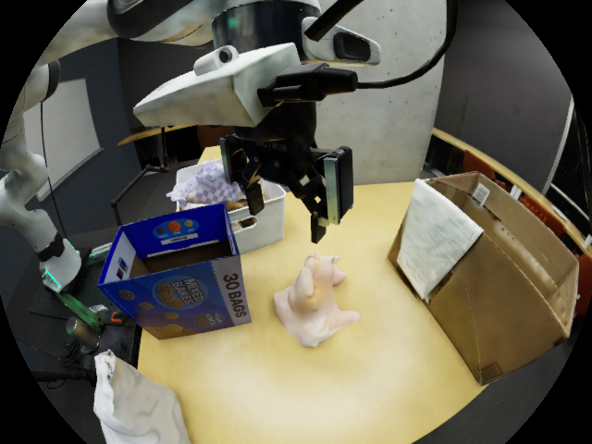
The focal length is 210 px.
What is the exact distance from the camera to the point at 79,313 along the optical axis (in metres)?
0.313

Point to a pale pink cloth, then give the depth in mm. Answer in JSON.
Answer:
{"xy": [302, 301], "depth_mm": 399}

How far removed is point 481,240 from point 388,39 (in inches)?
30.42

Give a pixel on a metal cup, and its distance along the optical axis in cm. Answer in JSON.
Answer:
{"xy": [87, 333], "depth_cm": 28.3}

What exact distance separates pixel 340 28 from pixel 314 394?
510 millimetres

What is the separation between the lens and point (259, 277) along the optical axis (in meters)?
0.535

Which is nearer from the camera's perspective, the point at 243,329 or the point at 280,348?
the point at 280,348

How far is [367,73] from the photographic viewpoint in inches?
24.36

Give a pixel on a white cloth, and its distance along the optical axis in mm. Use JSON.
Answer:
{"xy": [433, 240], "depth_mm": 385}

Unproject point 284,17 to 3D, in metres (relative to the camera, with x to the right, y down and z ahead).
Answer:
(-0.007, -0.129, 0.087)

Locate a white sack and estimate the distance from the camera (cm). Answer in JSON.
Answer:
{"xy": [131, 394], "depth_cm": 14.9}

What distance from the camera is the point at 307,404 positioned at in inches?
11.38

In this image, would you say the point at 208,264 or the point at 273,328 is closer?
the point at 208,264

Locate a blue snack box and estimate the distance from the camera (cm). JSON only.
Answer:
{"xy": [154, 258], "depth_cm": 41.2}

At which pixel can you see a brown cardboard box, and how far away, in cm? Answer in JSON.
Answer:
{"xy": [502, 289], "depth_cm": 23.0}

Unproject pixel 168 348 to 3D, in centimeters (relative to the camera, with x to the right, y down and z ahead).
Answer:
(-29.0, 28.8, 35.6)

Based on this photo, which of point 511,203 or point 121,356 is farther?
point 511,203

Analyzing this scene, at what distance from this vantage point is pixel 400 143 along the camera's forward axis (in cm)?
83.8

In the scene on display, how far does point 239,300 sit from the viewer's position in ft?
1.193

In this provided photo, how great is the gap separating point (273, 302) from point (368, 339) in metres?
0.239

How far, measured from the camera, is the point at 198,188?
0.513 meters

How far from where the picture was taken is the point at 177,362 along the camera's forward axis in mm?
334

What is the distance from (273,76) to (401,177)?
106.8 centimetres
